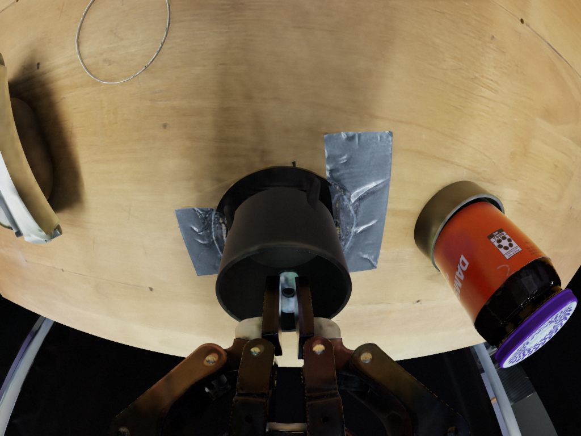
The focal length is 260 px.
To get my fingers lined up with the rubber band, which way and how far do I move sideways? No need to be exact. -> left: 14 centimeters
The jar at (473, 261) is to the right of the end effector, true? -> yes
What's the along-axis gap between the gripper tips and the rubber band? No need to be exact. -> 7 centimeters
